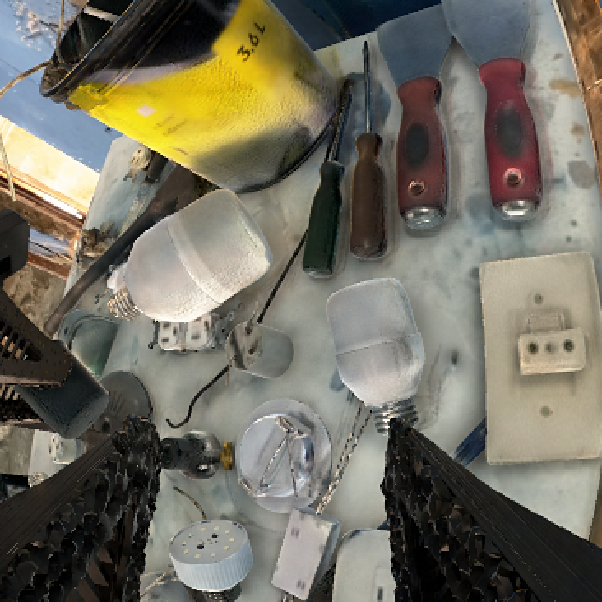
Length of the straight line joining the large white bulb seen at <214, 237> and the surface at <592, 397>? Roughly is fine.
Answer: 10 inches
Say the depth of the cream wall plate seen at <545, 318>. Roughly is fine.
Answer: 8 inches
Would the large white bulb seen at <214, 237> be more than 20 inches from the camera in this shot? Reply YES or NO.
Answer: NO
The surface at <254, 331>: less than 30 inches from camera? Reply YES or NO.
Answer: YES
What distance separates the surface at <61, 357> from the camera? Roughly is fine.
Answer: 8 inches
